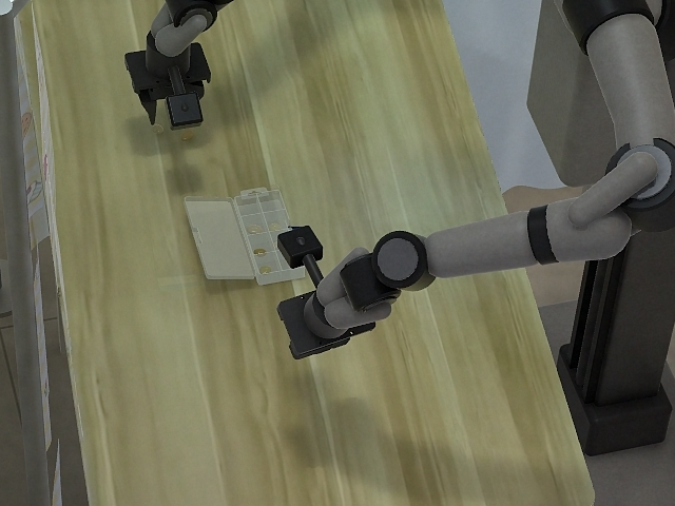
Relative to the camera, the spot at (175,468) sits at a depth of 9.6 ft.
Relative to the camera, the spot at (11,174) sits at a depth of 6.9 ft.
Relative to the camera, the spot at (598,138) sits at a depth of 10.0 ft.
The estimated depth of the clear plastic compartment box @ (225,240) from the camera is 10.3 ft.
The scene depth at the spot at (661,132) is 8.6 ft.
